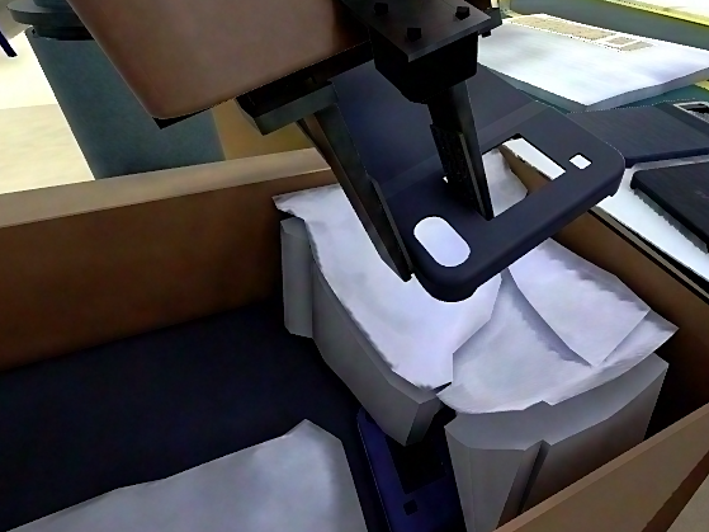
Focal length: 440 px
With the point at (705, 175) set to zero depth, the point at (547, 41) sits at 35.4 centimetres.
With the navy blue phone case at (632, 140) set to zero depth, the point at (496, 154) sits at 10.6 centimetres.
With the point at (178, 414) set to zero depth, the point at (155, 128) sits at 14.9 centimetres.
The point at (532, 28) appears at a camera distance of 76.3 centimetres.
The vector from the navy blue phone case at (632, 140) to the point at (532, 28) has a length of 50.8 centimetres.
Relative to the camera, the point at (614, 66) sits at a depth of 56.5 centimetres.
From the point at (496, 154) to the point at (547, 41) it is 37.1 centimetres.
